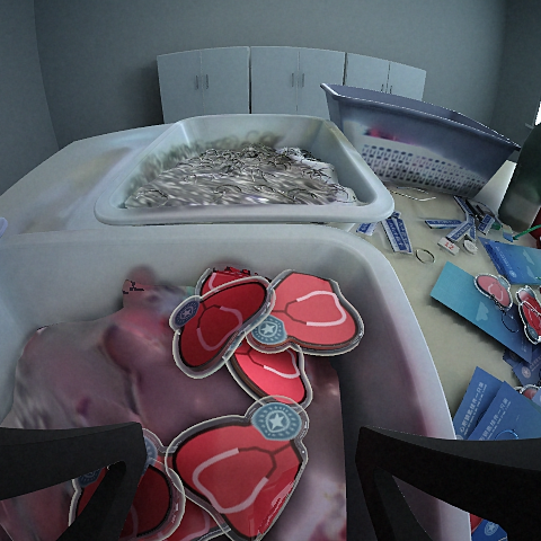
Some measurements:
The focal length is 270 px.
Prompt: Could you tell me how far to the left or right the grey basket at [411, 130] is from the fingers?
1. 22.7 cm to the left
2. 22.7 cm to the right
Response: 2.

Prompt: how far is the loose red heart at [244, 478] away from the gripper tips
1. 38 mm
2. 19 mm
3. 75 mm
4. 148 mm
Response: 2.

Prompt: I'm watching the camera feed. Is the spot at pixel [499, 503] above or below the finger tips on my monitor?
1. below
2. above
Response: 1.

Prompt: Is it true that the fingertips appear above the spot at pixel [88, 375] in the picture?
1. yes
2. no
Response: 2.

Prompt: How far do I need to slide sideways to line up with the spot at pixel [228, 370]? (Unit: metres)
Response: 0.012 m to the left

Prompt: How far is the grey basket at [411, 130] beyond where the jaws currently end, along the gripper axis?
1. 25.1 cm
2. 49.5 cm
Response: 1.

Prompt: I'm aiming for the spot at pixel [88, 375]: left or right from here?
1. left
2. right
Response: 1.

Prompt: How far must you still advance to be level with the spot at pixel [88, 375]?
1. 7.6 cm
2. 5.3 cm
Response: 2.

